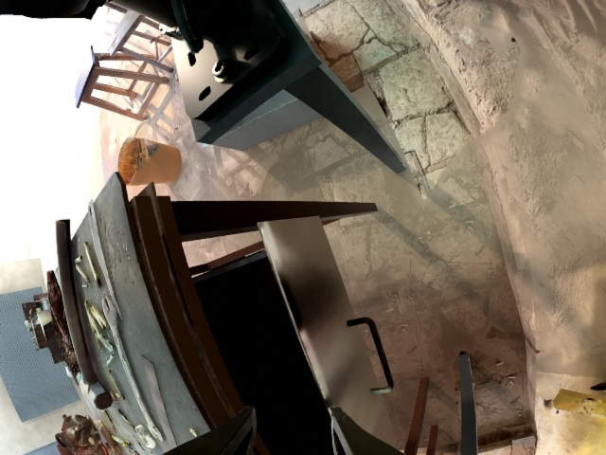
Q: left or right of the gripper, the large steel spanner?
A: Left
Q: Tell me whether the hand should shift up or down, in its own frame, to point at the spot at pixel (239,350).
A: Down
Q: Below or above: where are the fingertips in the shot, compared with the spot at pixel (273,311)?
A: Below
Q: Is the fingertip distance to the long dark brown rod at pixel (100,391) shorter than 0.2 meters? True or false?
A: False
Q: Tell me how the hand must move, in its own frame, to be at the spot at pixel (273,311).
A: 0.041 meters left / 0.031 meters down / 0.272 meters forward
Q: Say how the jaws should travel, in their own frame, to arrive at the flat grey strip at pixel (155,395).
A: 0.154 meters left / 0.078 meters down / 0.092 meters forward
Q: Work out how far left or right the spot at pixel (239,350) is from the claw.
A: 0.111 meters left
